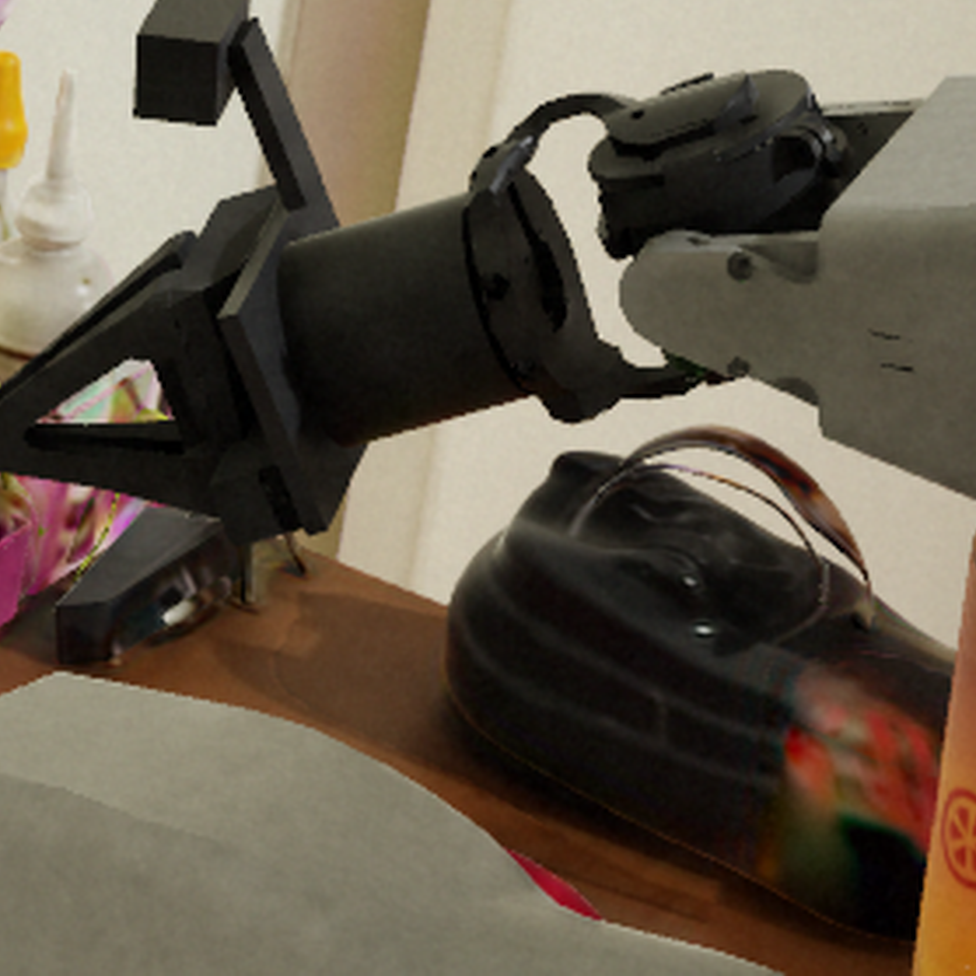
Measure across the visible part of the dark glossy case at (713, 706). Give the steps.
Real span ≈ 11.1 cm
Edges: (650, 831), (824, 489)
Span in pixels = √((824 − 650)² + (831 − 489)²) = 384 px
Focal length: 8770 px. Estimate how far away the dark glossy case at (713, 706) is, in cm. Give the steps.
Depth = focal length × real span / span in pixels = 8770 × 11.1 / 384 = 253.5 cm
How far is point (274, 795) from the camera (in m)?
1.730
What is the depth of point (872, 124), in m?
2.305
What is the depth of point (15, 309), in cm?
253.5
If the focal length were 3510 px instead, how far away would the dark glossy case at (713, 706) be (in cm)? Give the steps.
Depth = focal length × real span / span in pixels = 3510 × 11.1 / 384 = 101.5 cm
